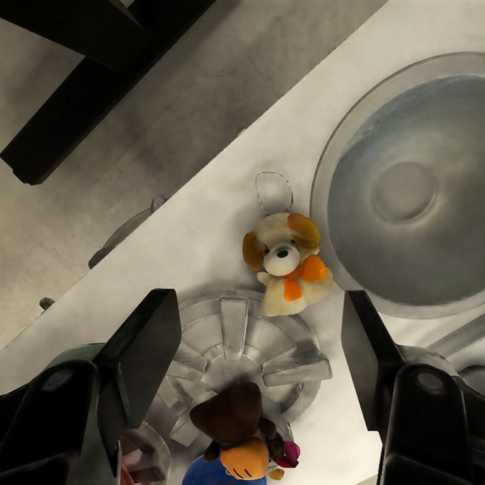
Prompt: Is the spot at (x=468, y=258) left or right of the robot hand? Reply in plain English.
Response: Looks like right.

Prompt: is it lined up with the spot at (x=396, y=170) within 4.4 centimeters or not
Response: nope

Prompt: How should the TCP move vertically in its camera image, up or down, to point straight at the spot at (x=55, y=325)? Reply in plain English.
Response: I'd say down.

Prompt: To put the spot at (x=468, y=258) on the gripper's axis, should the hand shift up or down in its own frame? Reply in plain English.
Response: The gripper should go down.

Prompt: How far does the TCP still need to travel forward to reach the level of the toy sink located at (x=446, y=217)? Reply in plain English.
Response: 14.7 centimeters from the fingertips.

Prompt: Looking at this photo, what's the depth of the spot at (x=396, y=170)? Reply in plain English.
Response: That's 24.1 centimeters.

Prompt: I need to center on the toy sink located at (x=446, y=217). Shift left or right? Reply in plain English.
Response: The toy sink located at (x=446, y=217)? right.

